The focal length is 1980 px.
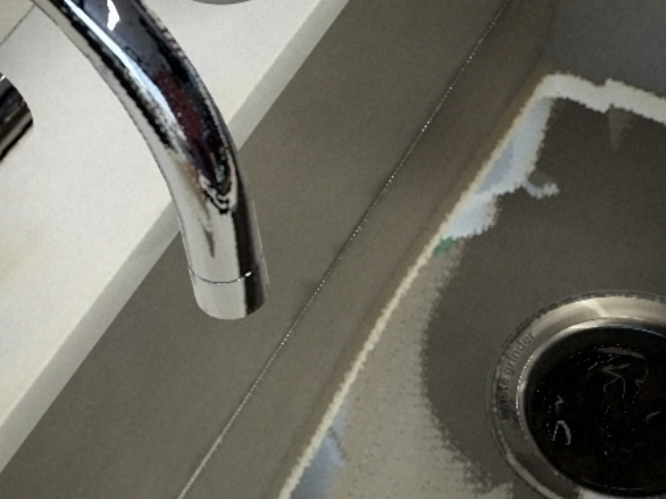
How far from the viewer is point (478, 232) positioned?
2.809 ft

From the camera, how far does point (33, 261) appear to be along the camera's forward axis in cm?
63.5

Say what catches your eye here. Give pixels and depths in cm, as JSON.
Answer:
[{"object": "small faucet spout", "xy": [150, 52], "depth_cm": 40.2}]

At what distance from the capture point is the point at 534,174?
2.874 feet

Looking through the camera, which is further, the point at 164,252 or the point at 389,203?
the point at 389,203

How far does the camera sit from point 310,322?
825mm

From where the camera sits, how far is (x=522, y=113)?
0.897m

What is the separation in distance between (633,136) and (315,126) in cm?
18.8

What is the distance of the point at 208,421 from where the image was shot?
77.3cm

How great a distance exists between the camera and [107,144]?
2.181 ft

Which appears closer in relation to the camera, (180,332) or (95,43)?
(95,43)

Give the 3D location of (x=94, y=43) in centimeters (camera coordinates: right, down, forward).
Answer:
(-4.9, -4.2, 40.1)

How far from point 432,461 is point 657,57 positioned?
242mm

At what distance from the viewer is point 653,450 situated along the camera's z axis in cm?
81.2

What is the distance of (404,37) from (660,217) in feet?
0.459

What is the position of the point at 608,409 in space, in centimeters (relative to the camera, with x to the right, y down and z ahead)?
(11.4, 6.7, 82.7)

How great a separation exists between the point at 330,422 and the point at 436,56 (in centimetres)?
17.7

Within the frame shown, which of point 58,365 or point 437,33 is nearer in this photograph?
point 58,365
